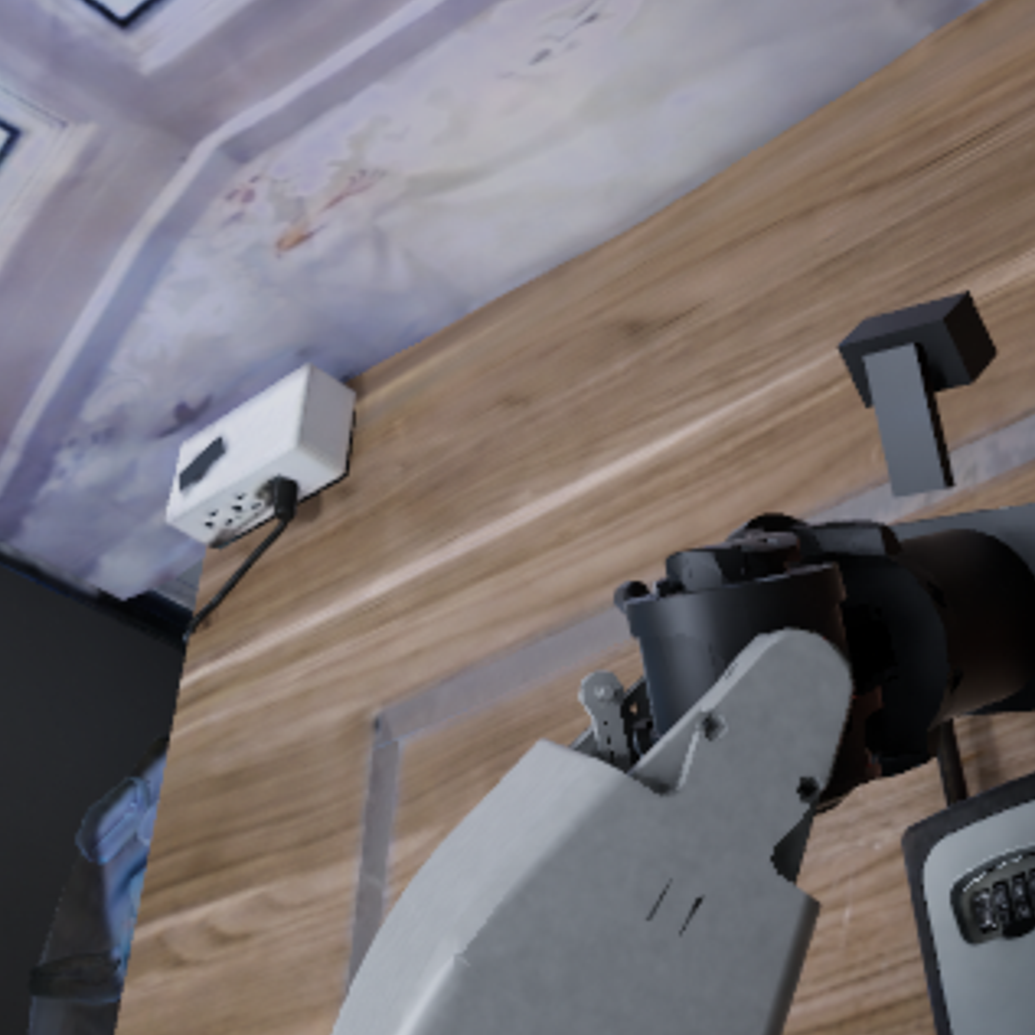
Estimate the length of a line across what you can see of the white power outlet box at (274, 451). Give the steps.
Physical size ≈ 15.4 cm
Edges: (166, 516), (355, 403)
Size in pixels = √((355 − 166)² + (516 − 403)²) = 220 px
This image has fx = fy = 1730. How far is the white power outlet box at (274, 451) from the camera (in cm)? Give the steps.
Depth = focal length × physical size / size in pixels = 1730 × 15.4 / 220 = 121.1 cm
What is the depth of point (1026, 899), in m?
0.608
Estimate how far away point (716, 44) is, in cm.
94.2
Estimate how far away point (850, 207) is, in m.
0.919
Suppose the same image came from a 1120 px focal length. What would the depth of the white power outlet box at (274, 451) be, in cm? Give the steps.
Depth = focal length × physical size / size in pixels = 1120 × 15.4 / 220 = 78.4 cm
